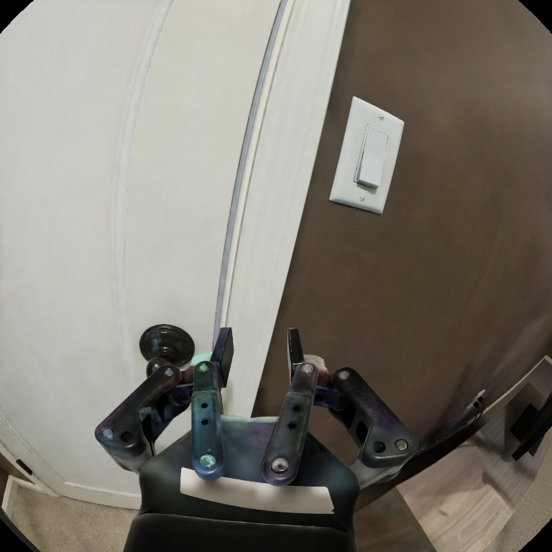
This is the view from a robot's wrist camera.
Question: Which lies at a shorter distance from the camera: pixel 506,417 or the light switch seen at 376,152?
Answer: The light switch seen at 376,152, by the look of it.

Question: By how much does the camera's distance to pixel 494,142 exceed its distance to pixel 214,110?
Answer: That's about 9.1 centimeters.

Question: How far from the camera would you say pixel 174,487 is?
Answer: It's about 6.1 centimeters away.

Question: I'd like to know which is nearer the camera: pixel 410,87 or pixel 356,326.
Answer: Pixel 410,87, I think.

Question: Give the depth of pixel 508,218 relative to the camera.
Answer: Approximately 36.8 centimeters.

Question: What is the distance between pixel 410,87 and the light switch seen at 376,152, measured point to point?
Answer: About 10.9 centimeters, straight-line.

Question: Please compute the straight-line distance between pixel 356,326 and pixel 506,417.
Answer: They're about 119.3 centimeters apart.

